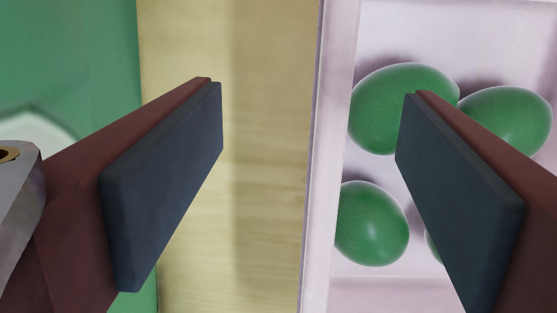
How far from the camera would you say the green lime at x=375, y=210 is?

253 mm

Which one's further back, the spot at x=282, y=239 or the spot at x=315, y=1?

The spot at x=282, y=239

How far does the camera sit from the spot at x=448, y=198?

65 mm

From where the camera stands, is the spot at x=453, y=283 or the spot at x=302, y=148 closer?

The spot at x=453, y=283

What depth would a depth sensor at the camera report for the spot at x=316, y=18?

256 mm

How far off is the spot at x=256, y=242 from whoever took this picture?

324 mm

Tell me the distance between the spot at x=315, y=1 and the green lime at x=375, y=210.

141 mm

